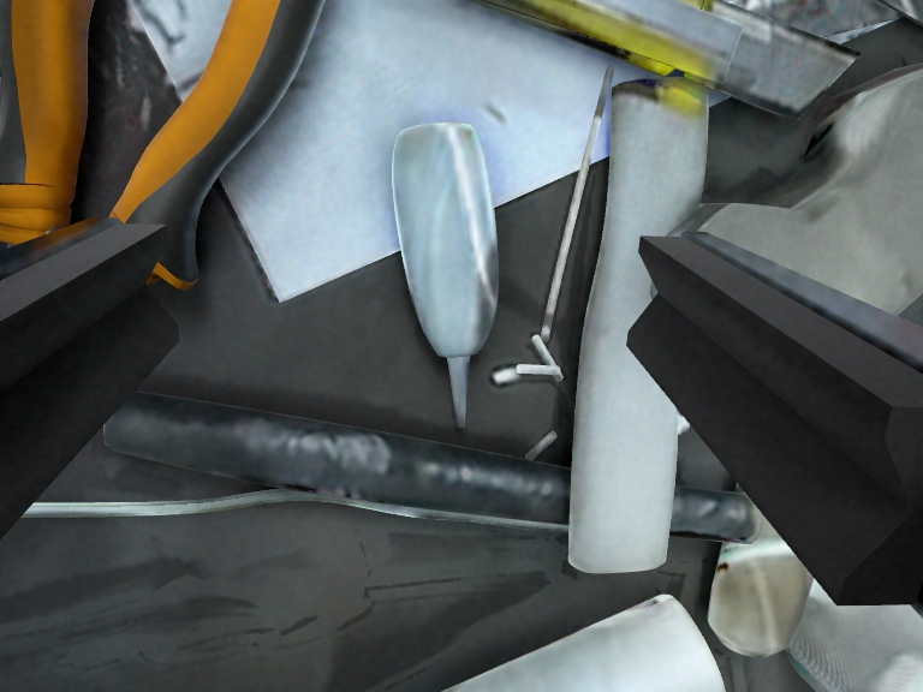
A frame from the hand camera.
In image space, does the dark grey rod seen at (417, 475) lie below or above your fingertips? below
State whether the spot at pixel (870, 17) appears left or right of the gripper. right
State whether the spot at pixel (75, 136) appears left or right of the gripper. left
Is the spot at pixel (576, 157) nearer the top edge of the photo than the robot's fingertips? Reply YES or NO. YES
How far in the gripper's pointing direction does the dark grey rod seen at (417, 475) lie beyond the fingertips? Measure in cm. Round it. 5 cm
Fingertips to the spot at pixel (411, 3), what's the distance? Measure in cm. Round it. 10 cm
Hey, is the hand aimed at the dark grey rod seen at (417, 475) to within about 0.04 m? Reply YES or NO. NO
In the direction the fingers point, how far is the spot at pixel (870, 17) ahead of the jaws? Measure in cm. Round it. 10 cm
